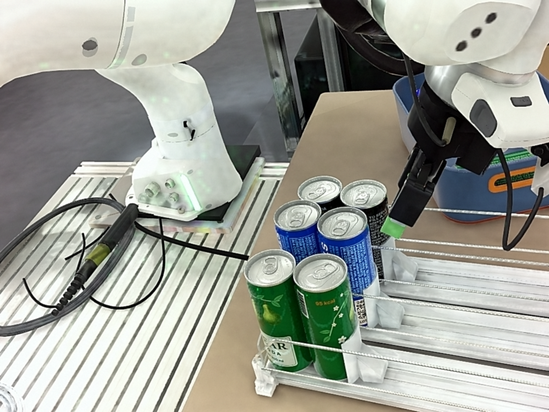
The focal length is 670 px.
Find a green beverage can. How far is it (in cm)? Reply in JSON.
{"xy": [333, 323], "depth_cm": 63.4}
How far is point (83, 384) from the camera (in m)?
0.949
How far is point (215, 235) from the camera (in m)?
1.172
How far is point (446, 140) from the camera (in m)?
0.576
